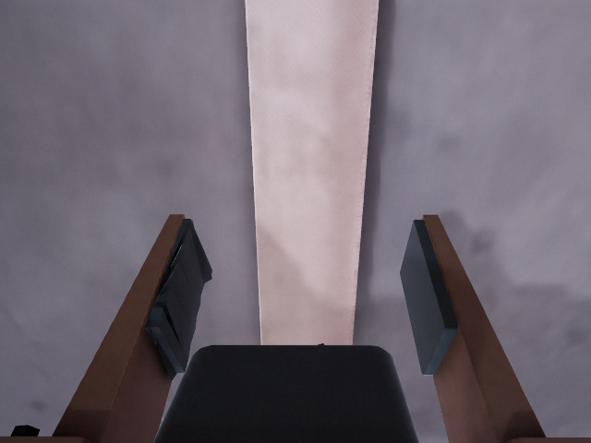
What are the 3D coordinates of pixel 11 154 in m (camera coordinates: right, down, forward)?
(-0.108, -0.026, 0.147)

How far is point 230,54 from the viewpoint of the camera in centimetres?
13.0

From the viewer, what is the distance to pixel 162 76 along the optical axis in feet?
0.44

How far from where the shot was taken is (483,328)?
80mm

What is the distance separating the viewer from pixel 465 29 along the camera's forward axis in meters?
0.12

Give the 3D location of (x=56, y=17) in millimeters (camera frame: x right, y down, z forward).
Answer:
(-79, -68, 127)

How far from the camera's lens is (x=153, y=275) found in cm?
9.4

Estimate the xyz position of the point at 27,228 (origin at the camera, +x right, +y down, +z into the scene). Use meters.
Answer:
(-0.111, 0.003, 0.159)

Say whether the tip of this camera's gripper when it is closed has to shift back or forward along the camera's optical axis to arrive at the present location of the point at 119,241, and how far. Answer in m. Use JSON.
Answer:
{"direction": "forward", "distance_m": 0.043}

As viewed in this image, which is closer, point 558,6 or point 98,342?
point 558,6

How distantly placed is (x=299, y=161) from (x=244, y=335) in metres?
0.09

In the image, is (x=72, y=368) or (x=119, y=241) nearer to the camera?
(x=119, y=241)

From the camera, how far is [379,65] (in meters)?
0.13

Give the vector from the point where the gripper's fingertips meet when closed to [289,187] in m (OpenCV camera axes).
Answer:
(-0.005, -0.020, 0.015)

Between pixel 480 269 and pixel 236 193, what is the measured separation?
4.37 inches

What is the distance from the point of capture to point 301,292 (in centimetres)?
14.9

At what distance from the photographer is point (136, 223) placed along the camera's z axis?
15.7 cm

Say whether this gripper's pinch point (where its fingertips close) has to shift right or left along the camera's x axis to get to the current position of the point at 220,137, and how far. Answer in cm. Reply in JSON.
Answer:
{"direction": "left", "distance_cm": 3.1}

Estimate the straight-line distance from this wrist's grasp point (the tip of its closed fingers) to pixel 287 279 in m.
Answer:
0.03

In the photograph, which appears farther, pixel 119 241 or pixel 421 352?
pixel 119 241

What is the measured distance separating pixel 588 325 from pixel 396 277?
99 mm

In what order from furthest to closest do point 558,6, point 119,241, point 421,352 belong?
point 119,241, point 558,6, point 421,352

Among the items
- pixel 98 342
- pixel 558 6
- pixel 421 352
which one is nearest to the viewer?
pixel 421 352

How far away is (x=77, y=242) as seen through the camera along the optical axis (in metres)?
0.16

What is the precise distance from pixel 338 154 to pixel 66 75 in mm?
100

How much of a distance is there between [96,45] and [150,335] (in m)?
0.10

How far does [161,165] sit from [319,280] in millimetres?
76
